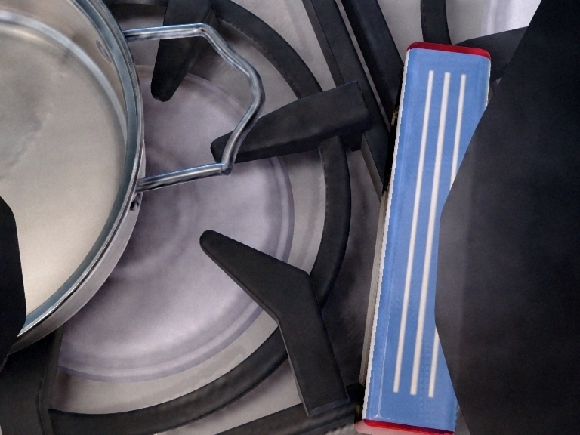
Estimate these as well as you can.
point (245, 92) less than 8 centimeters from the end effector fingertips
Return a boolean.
False
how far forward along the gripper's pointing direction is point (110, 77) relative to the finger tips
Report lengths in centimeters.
13.2 centimeters.
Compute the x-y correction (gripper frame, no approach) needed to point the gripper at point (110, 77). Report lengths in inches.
1.5 inches to the left / 0.5 inches down.
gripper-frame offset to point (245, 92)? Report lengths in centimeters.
0.7 centimeters to the left / 2.2 centimeters down / 15.2 centimeters forward.
